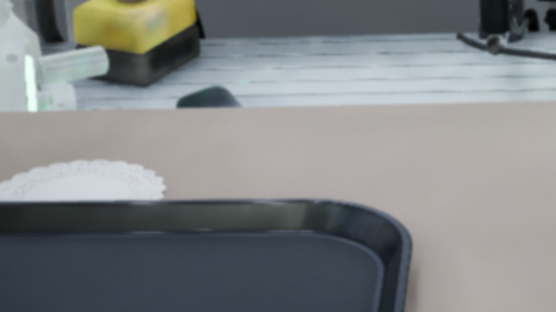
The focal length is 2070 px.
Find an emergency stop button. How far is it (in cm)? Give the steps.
Position in the image: (148, 43)
Edges: (73, 19), (195, 19)
Size in pixels = 195 - 73 = 122 px
Real size ≈ 10.5 cm
Distance = focal length * real size / size in pixels = 2070 * 10.5 / 122 = 178.2 cm
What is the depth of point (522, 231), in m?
1.089
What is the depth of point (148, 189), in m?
1.148
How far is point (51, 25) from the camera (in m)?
1.787
